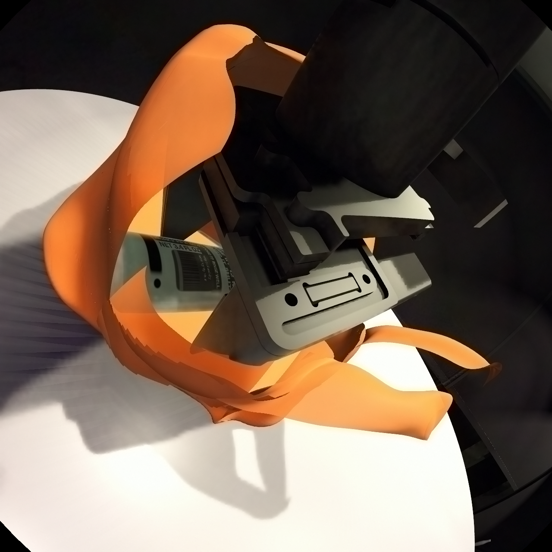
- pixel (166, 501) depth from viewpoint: 0.06 m
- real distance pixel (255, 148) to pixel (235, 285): 0.04 m
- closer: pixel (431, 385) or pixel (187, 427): Pixel (187, 427)
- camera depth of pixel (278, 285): 0.06 m
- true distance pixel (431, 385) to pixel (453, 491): 0.28 m
